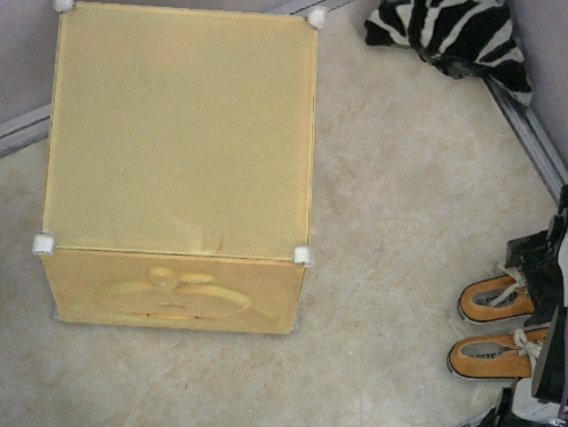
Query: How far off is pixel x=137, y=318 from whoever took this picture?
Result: 2.17 meters
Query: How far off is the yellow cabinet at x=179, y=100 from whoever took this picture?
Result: 1.97 meters
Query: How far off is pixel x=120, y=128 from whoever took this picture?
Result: 1.95 meters
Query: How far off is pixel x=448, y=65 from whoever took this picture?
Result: 2.38 meters
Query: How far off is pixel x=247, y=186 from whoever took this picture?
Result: 1.93 meters
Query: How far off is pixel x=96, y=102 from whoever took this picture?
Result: 1.96 meters
